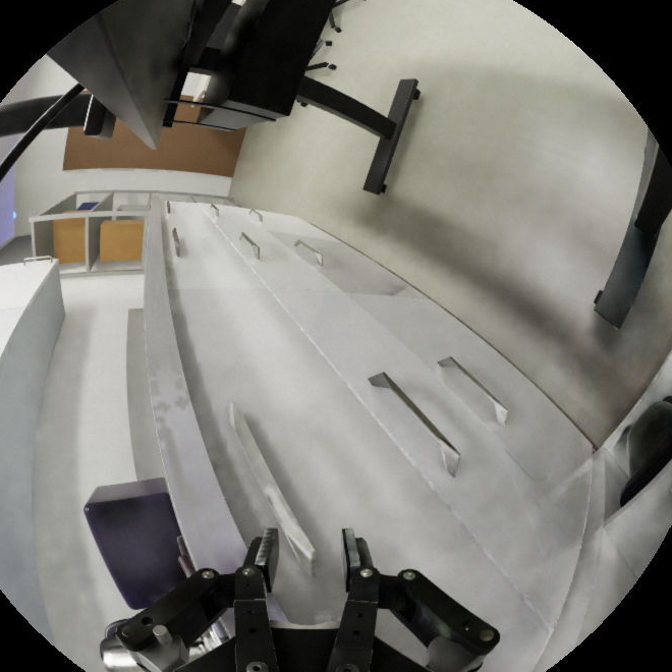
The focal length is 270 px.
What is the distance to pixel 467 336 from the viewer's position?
2.301ft

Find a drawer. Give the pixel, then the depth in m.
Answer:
(182, 244), 0.577 m

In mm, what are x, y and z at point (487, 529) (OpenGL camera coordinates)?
(166, -202, -210)

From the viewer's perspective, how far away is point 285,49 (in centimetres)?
26.3

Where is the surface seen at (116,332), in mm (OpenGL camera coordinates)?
(-1069, 28, -1041)

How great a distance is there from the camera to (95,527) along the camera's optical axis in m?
0.27

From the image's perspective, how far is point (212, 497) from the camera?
148mm

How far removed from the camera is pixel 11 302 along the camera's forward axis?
470 mm

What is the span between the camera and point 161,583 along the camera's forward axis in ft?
0.98

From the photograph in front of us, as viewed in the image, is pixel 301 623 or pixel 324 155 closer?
pixel 301 623

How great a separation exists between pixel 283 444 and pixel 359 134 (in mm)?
1500

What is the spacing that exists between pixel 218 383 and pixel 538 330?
854 millimetres

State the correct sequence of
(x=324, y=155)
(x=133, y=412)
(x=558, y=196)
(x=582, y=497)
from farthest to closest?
(x=324, y=155), (x=133, y=412), (x=558, y=196), (x=582, y=497)

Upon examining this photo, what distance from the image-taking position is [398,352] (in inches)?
18.42

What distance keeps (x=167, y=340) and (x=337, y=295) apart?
0.39 meters

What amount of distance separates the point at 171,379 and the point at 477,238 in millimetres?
951

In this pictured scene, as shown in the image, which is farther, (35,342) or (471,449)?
(35,342)

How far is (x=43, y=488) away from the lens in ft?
1.23
